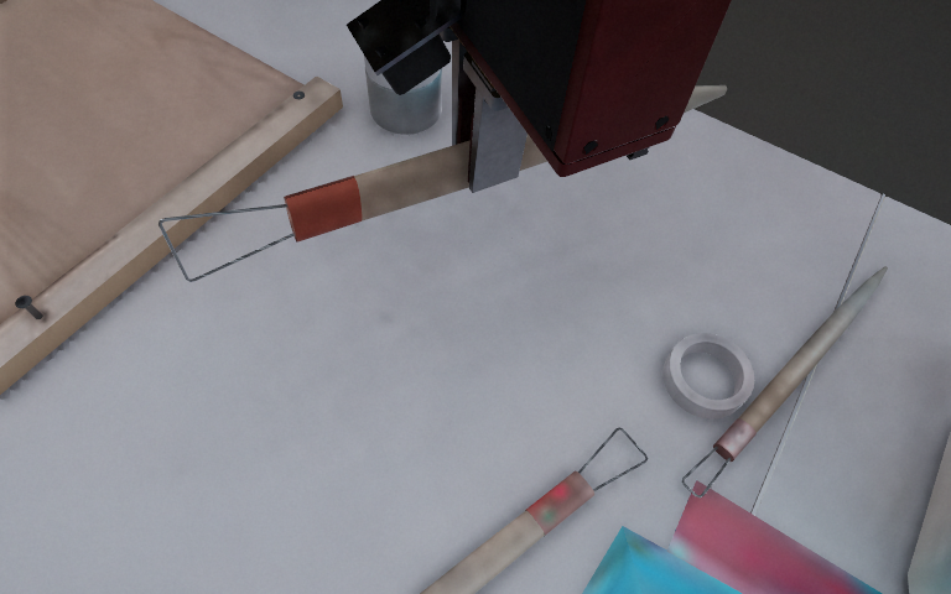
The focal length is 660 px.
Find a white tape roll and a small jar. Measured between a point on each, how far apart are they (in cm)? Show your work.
White tape roll: at (741, 379), depth ≈ 35.3 cm
Small jar: at (425, 109), depth ≈ 43.3 cm
Gap in the image plane ≈ 24.1 cm
Depth gap = 43.3 − 35.3 = 8.0 cm
Distance = √(gap in the image plane² + depth gap²) = √(24.1² + 8.0²) = 25.4 cm
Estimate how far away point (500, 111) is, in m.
0.267
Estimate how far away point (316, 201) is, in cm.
27.5
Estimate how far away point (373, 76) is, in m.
0.414
